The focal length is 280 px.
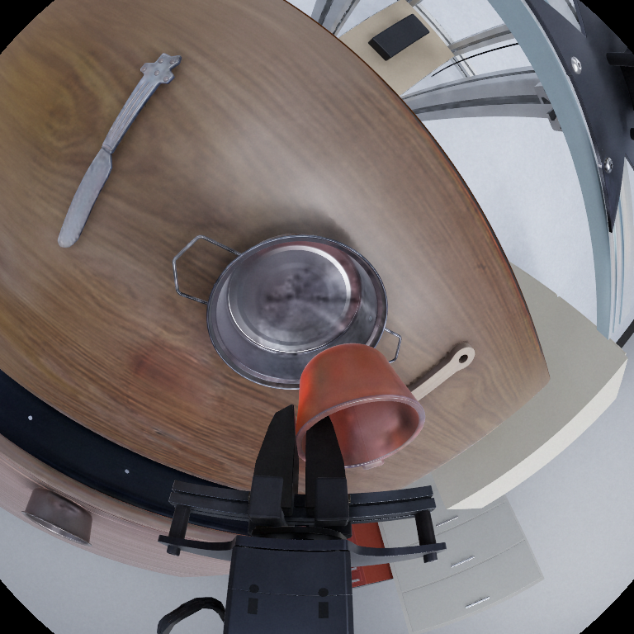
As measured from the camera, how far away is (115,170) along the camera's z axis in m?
0.114

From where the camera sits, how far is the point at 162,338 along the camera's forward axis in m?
0.177

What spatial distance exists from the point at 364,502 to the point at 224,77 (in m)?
0.197

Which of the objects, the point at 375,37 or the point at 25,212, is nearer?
the point at 25,212

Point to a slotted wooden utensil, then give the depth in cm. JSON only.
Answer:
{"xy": [445, 371], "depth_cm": 22.7}

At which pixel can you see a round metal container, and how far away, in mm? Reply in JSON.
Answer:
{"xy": [68, 518], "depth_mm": 216}

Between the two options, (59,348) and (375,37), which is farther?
(375,37)

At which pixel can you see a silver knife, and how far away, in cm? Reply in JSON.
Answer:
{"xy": [86, 193], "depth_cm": 11.4}

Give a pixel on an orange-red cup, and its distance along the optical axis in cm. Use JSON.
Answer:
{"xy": [384, 421], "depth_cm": 14.1}

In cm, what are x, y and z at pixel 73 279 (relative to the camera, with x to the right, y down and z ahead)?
(-16.5, -2.5, 14.1)

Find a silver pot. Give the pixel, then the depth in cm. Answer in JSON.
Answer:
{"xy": [253, 295], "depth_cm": 17.0}

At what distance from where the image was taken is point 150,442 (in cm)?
24.1

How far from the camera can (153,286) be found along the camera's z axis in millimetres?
156

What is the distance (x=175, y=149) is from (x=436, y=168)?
0.480 ft

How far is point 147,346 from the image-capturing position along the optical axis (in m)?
0.179

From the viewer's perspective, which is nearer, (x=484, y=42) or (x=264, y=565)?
(x=264, y=565)

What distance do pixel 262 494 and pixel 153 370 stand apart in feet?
0.511

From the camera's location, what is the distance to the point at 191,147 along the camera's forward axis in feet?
0.388

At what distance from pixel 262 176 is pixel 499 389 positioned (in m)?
0.325

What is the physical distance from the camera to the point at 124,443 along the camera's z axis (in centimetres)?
23.9

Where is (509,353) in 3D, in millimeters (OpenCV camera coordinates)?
(201, 38, 247)

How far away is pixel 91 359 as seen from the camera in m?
0.177
